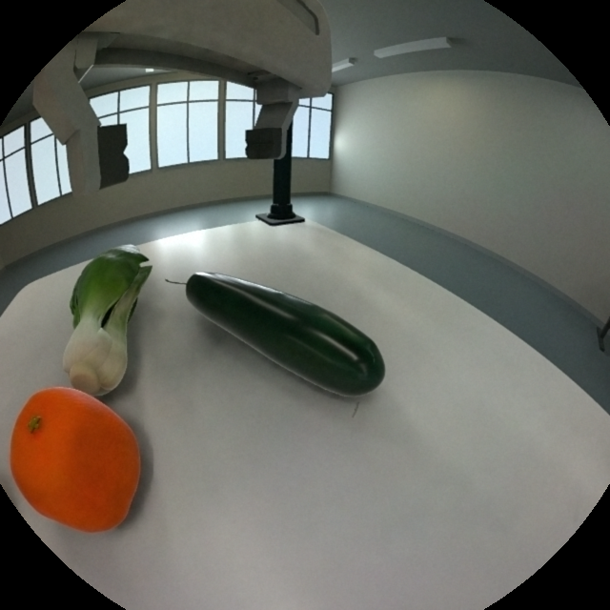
> What's the grasp width for the green cucumber? Tell me briefly.
The width of the green cucumber is 4.0 centimeters.
> I'd like to know which is nearer the camera: the orange fruit or the green cucumber. Answer in a sentence.
Between the orange fruit and the green cucumber, the one closer to the camera is the orange fruit.
